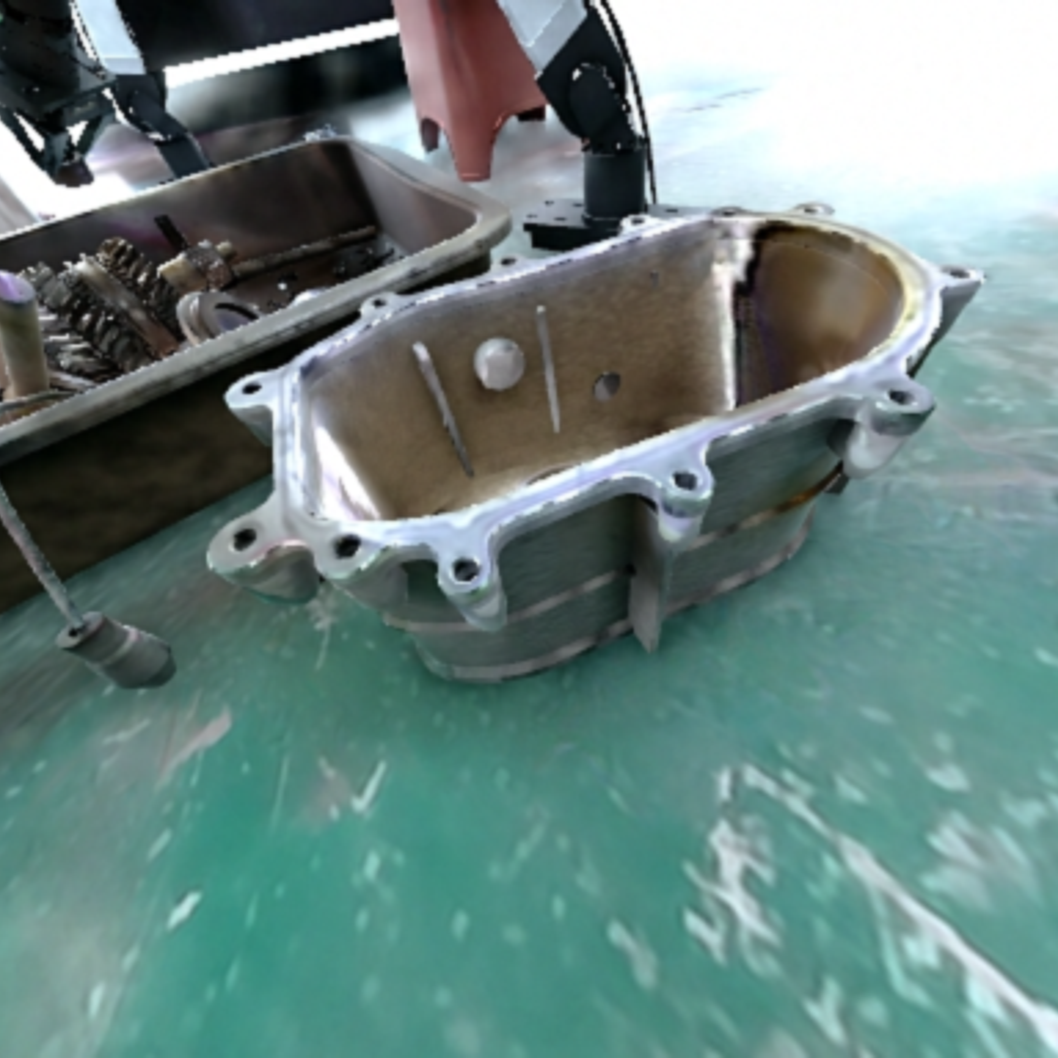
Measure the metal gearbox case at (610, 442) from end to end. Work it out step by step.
Physical span ≈ 23.2 cm
Edges: (212, 568), (939, 339)
Span in the image = √((939 − 212)² + (568 − 339)²) = 762 px
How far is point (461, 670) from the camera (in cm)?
21.7
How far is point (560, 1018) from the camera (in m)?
0.15
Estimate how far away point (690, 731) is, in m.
0.20
